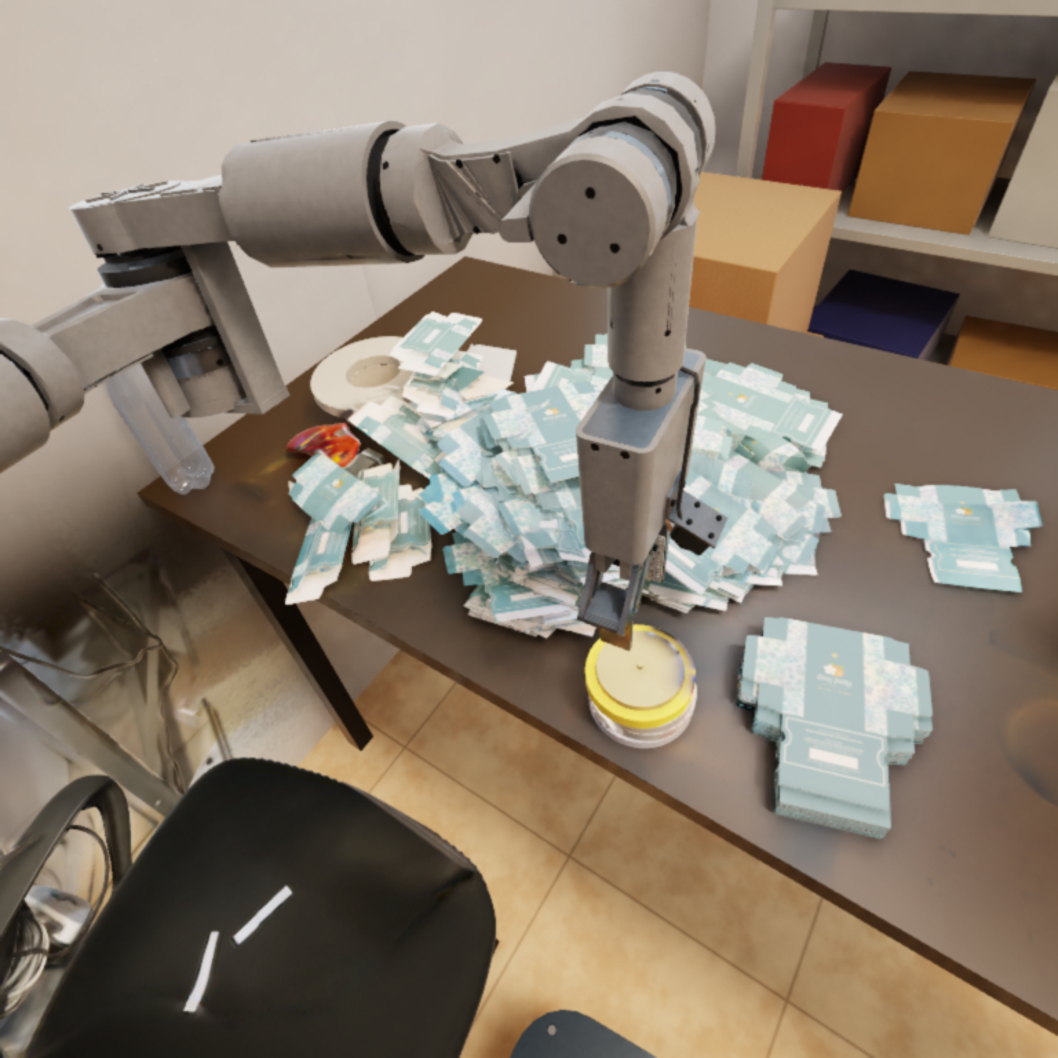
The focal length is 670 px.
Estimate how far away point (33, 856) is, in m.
0.81
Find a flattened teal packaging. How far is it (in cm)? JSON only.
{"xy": [313, 561], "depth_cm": 75.3}
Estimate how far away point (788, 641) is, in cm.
61.2
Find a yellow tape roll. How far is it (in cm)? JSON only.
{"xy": [635, 682], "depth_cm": 56.9}
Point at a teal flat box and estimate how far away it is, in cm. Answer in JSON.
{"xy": [860, 677], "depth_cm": 58.2}
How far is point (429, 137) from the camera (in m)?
0.27
